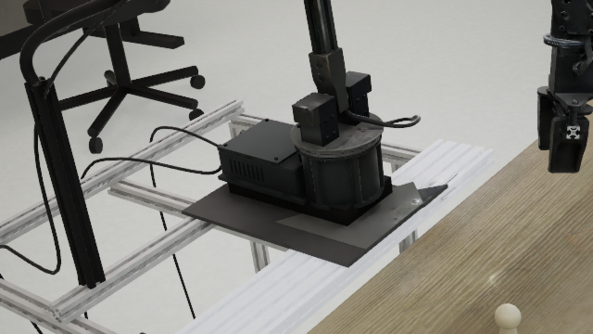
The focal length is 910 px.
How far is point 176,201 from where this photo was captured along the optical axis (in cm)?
114.4

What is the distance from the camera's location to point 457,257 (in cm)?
89.5

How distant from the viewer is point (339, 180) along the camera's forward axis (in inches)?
38.16

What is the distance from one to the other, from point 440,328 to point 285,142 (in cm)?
33.8

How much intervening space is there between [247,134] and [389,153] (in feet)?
0.708

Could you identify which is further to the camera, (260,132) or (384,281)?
(260,132)

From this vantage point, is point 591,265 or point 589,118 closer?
point 591,265

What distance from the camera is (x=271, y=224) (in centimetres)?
100.6

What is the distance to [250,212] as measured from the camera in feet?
3.404

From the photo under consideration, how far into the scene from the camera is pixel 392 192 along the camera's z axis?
1035 mm

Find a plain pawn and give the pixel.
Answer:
(510, 320)

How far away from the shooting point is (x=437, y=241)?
926 millimetres

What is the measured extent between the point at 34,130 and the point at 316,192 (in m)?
0.300

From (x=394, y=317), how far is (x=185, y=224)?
326mm

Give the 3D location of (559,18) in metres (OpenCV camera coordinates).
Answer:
(0.211, -0.119, 0.729)

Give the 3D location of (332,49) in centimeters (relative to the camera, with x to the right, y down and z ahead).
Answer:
(3.7, -12.2, 94.6)

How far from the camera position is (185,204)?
1.134m

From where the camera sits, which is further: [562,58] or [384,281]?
[384,281]
